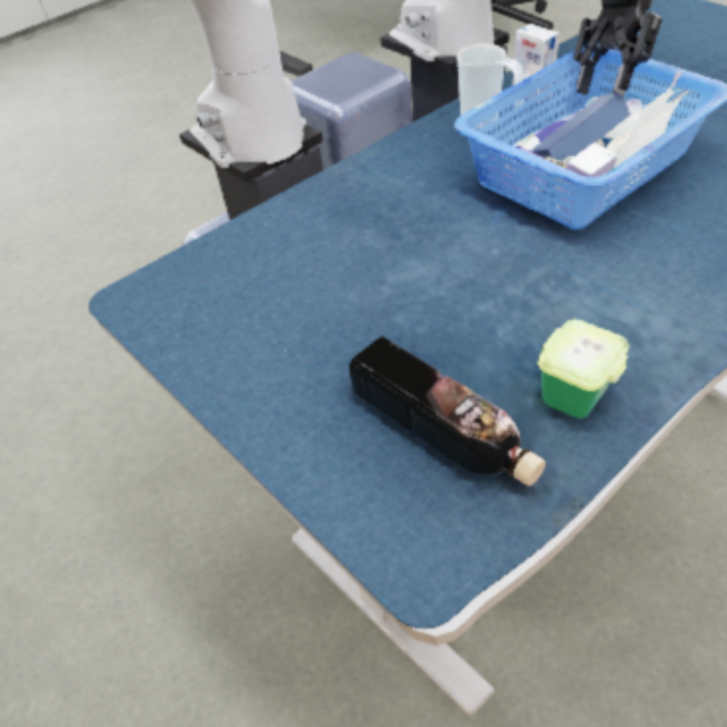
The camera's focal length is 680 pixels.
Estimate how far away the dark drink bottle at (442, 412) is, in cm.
79.3
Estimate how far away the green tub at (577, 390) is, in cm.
75.6
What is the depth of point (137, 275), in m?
1.02
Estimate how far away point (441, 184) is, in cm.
110.5
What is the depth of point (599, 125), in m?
1.06
